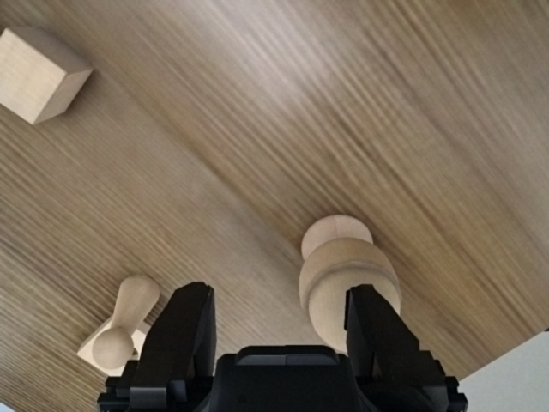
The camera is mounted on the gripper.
For the gripper to line up with pixel x=157, y=165, what vertical move in the gripper's own frame is needed? A rough figure will do. Reply in plain English.
It's 3cm up.
Estimate how far pixel x=157, y=165 sits to the left or right of the gripper tips. A rough figure will do. Reply in plain English.
7cm to the left.
Advance the TCP 15cm along its approach direction: would it remain short of the wooden cube?
no
What's the left-right, up-down, front-back correction to get the jaws on pixel x=476, y=51? A rough figure will do. Reply in plain English.
It needs 10cm to the right, 8cm up and 9cm forward.
What's the z-distance of pixel x=157, y=165 from the camera? A rough figure will do. Reply in plain English.
About 24cm.
Give the two-axis move, ignoring depth, that centers the gripper on the wooden cube. A rough figure will do. Reply in plain English.
You'd go 11cm to the left and 8cm up.
Is pixel x=299, y=305 right of the gripper or left of it? Reply in plain English.
Going by the photo, right.
